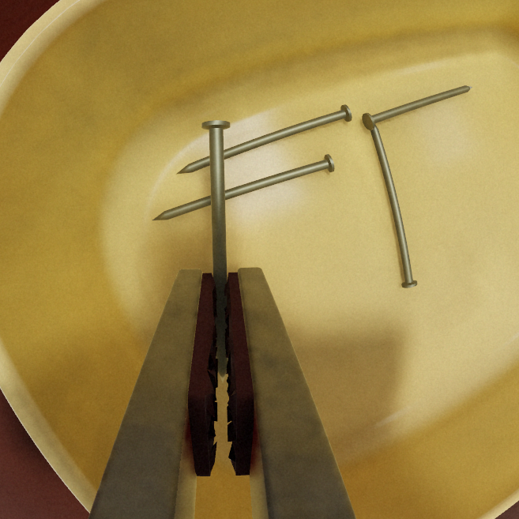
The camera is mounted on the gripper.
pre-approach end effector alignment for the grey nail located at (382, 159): Right 5.4 centimetres / up 3.4 centimetres.
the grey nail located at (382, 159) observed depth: 9.7 centimetres.
